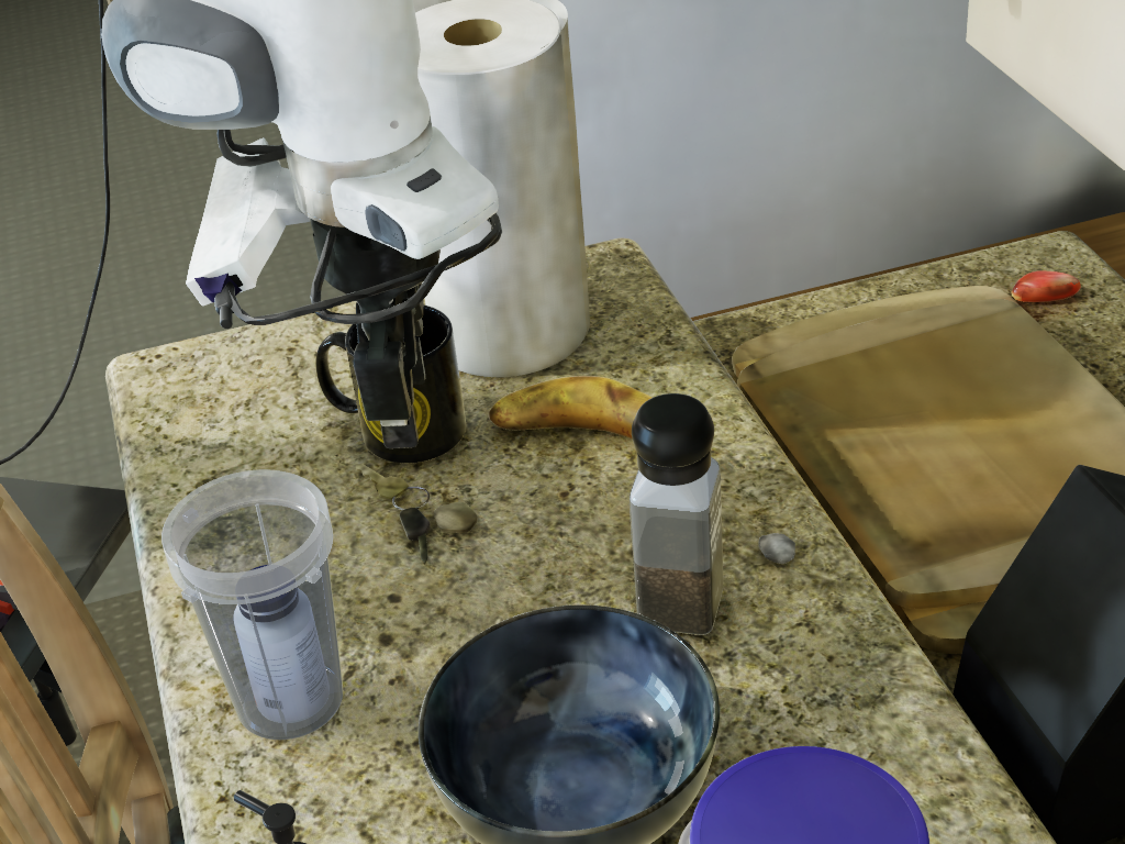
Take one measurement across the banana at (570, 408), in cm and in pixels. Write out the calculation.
Real size ≈ 4.1 cm
Endpoints: (569, 427), (572, 375)
Apparent size = √((572 - 569)² + (427 - 375)²) = 52 px
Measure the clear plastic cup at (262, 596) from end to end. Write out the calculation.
Real size ≈ 17.9 cm
Endpoints: (232, 473), (297, 737)
Apparent size = √((297 - 232)² + (737 - 473)²) = 272 px
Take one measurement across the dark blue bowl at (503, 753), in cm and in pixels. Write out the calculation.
Real size ≈ 18.3 cm
Endpoints: (418, 724), (719, 724)
Apparent size = 719 - 418 = 301 px
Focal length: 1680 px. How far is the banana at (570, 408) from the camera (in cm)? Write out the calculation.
Distance from the camera = focal length × real size / apparent size = 1680 × 4.1 / 52 = 132.5 cm
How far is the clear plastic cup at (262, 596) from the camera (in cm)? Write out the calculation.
Distance from the camera = focal length × real size / apparent size = 1680 × 17.9 / 272 = 110.6 cm
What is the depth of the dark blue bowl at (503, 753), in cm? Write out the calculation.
Distance from the camera = focal length × real size / apparent size = 1680 × 18.3 / 301 = 102.1 cm
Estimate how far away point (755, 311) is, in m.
1.67
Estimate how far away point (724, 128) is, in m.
2.95
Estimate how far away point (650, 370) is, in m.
1.40
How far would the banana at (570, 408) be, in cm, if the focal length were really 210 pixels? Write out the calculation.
Distance from the camera = focal length × real size / apparent size = 210 × 4.1 / 52 = 16.6 cm
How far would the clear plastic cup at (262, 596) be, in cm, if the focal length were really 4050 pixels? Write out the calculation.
Distance from the camera = focal length × real size / apparent size = 4050 × 17.9 / 272 = 266.5 cm
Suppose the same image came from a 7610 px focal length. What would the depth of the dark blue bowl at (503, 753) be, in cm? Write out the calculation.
Distance from the camera = focal length × real size / apparent size = 7610 × 18.3 / 301 = 462.7 cm
